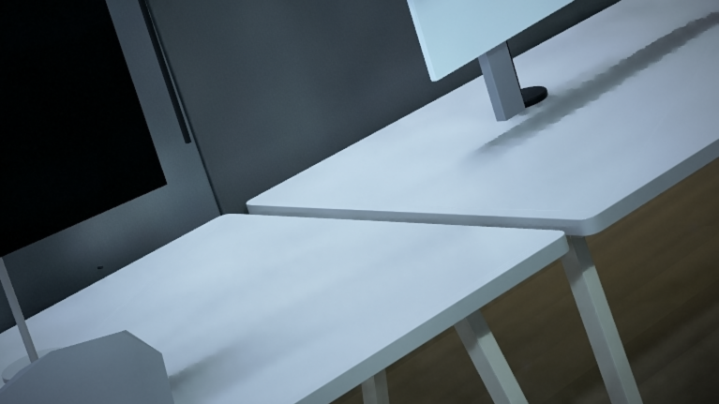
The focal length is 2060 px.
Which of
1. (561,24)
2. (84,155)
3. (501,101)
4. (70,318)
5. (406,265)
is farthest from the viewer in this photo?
(561,24)

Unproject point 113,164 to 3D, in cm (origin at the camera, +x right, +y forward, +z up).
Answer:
(-31.5, 264.2, 4.8)

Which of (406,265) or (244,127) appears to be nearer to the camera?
(406,265)

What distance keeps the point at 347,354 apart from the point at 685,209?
249.4cm

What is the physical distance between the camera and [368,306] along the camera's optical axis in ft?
8.825

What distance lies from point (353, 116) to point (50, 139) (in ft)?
3.238

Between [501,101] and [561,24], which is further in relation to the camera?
[561,24]

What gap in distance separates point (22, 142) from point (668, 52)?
129.4cm

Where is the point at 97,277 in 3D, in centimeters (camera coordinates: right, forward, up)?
(-40.5, 317.9, -11.7)

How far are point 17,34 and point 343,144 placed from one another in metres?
1.019

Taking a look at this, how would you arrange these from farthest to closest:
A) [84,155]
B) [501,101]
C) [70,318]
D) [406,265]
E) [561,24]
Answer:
[561,24] → [501,101] → [70,318] → [406,265] → [84,155]

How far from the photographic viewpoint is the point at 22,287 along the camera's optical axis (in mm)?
3095

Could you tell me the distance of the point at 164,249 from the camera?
10.594 feet

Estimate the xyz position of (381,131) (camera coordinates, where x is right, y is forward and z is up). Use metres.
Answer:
(0.037, 3.519, 0.120)

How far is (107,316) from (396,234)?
0.438 meters

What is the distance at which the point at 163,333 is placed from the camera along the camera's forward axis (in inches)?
111.72

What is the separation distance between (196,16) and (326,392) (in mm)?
1000

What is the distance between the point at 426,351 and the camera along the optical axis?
452.4 centimetres

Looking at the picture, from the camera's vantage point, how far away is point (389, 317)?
262.5 cm

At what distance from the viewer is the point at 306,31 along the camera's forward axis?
3.435 metres

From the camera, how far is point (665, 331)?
4231 millimetres

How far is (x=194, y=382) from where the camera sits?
261.1 cm

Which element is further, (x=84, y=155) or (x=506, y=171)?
(x=506, y=171)
